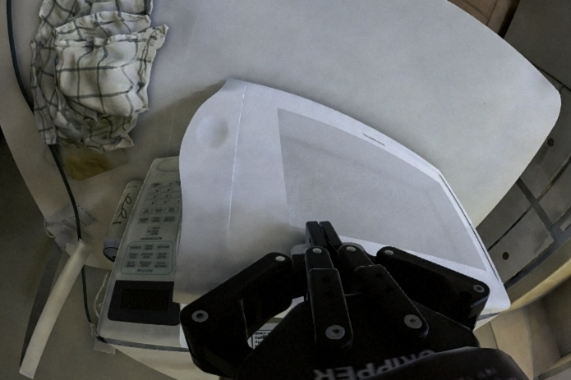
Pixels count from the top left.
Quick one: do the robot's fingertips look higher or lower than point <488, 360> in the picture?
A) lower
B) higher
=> B
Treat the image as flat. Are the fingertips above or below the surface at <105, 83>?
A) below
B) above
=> A
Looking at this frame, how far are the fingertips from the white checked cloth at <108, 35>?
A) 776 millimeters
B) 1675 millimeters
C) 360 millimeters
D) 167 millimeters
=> C
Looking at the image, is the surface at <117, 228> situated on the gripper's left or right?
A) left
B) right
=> A
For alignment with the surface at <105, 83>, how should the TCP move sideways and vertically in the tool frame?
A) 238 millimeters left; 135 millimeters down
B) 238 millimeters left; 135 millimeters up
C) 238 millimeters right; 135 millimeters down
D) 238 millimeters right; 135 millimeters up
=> B
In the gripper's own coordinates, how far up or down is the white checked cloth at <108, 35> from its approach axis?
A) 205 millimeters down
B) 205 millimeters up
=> B
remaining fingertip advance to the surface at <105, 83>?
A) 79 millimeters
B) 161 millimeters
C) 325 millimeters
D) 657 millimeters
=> B
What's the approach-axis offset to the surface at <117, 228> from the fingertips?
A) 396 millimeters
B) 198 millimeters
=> B
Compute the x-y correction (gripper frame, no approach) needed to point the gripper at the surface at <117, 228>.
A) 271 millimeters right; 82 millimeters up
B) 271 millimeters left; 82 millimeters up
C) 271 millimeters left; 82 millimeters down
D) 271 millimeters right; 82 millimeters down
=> C
